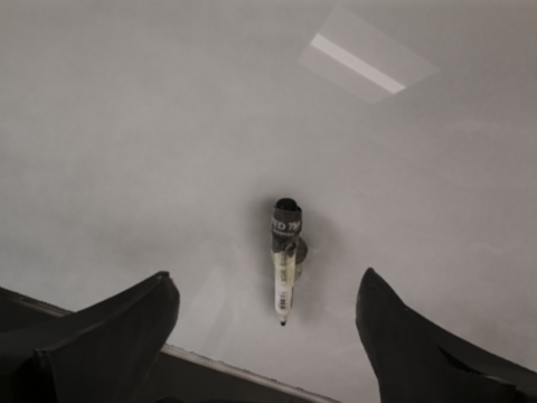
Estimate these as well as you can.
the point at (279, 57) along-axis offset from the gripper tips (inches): 2.3
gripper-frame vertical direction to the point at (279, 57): up
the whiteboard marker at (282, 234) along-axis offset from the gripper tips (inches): 2.5
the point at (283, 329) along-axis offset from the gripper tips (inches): 5.3
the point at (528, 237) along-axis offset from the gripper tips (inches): 3.5
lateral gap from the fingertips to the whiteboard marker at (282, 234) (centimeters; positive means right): +1.0
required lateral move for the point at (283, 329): right
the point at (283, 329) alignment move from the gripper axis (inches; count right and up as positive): (+0.7, -4.9)
